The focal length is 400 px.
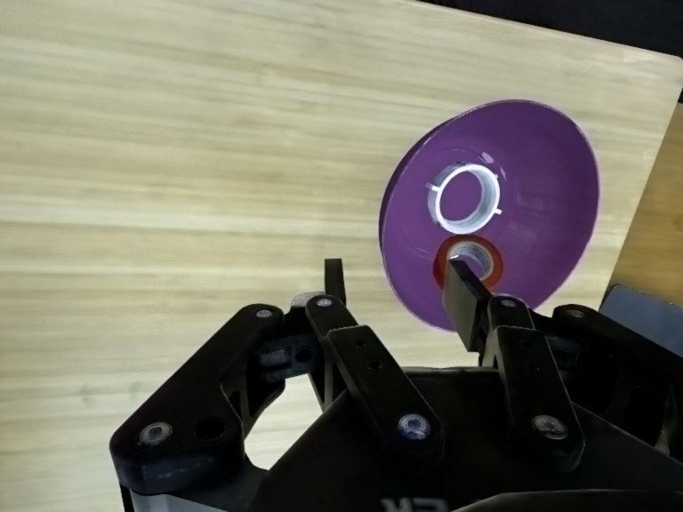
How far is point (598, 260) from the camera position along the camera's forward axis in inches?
15.17

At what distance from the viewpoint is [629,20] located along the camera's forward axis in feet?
3.989

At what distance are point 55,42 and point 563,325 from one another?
0.289 metres

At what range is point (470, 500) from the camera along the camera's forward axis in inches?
2.63

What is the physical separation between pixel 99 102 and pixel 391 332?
0.274m

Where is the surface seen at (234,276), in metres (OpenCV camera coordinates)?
(-0.081, 0.015, 0.303)

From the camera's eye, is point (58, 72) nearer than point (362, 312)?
Yes

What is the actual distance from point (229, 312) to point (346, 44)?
210mm

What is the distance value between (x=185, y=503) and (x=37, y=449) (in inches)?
13.31

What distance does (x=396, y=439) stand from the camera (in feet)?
0.231

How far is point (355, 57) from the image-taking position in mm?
268

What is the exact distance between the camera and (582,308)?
126mm

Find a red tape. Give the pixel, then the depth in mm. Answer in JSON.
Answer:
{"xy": [460, 241], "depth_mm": 318}

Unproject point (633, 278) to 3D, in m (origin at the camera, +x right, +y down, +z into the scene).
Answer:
(0.433, 0.034, 0.595)

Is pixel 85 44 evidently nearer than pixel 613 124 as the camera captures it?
Yes

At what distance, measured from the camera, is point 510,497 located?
4.2 centimetres

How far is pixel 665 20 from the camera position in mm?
1244

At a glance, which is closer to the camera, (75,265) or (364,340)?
(364,340)
